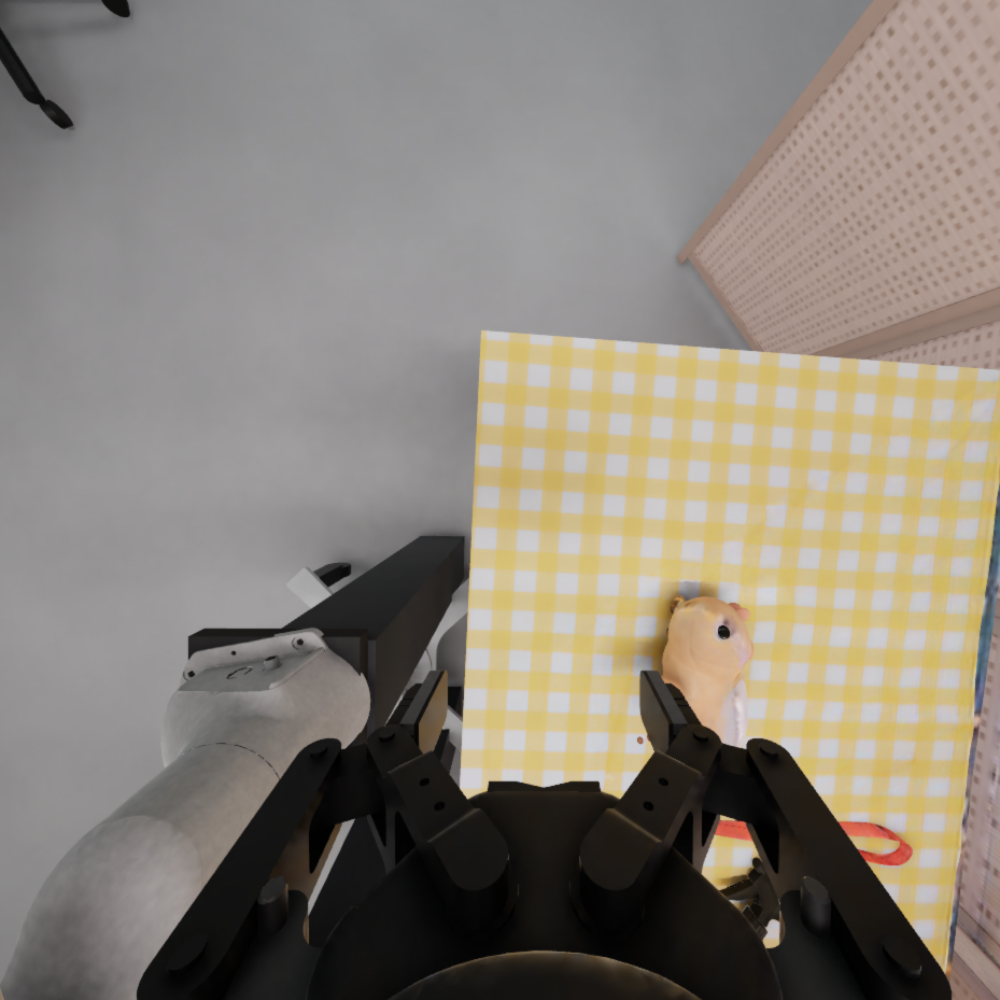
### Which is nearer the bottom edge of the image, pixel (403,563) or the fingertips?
the fingertips

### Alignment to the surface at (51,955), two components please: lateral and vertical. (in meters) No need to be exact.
left 0.29 m / down 0.18 m

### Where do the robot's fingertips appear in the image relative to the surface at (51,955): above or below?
above

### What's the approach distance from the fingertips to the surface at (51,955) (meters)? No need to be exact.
0.04 m

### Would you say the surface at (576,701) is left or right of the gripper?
right

